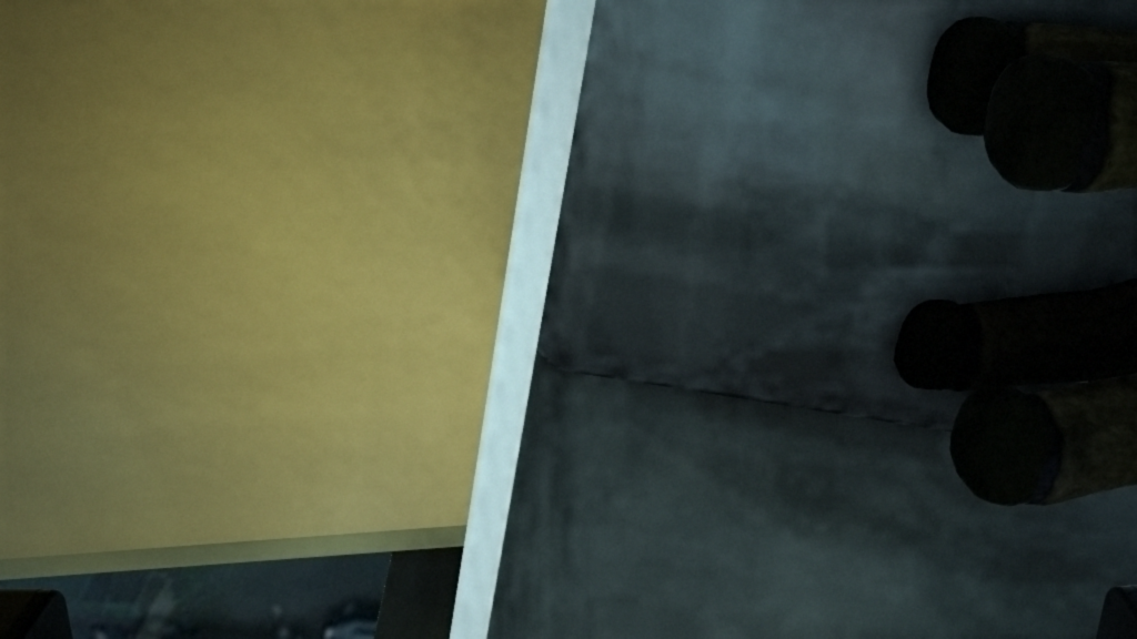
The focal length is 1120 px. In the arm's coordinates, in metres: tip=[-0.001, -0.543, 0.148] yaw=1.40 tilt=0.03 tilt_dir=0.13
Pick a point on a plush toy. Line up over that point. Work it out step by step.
Plush toy: at (1083, 437)
Going straight down, the gripper lands at: (570, 132)
Offset right in the image ≈ 0.114 m
Offset up in the image ≈ -0.061 m
Image right, in the arm's axes = (cos(yaw), sin(yaw)) = (cos(1.40), sin(1.40)) = (0.170, 0.985)
Image up, in the arm's axes = (-sin(yaw), cos(yaw)) = (-0.985, 0.170)
Move = offset right × image right + offset up × image up = 0.114 × (0.170, 0.985) + (-0.061) × (-0.985, 0.170) = (0.079, 0.102) m
Target = tip + move = (-0.001, -0.543) + (0.079, 0.102) = (0.078, -0.441) m
Length of the move = √(0.079² + 0.102²) = 0.129 m
Lined up before the move (within 0.02 m)? 0.129 ≥ 0.02, so no
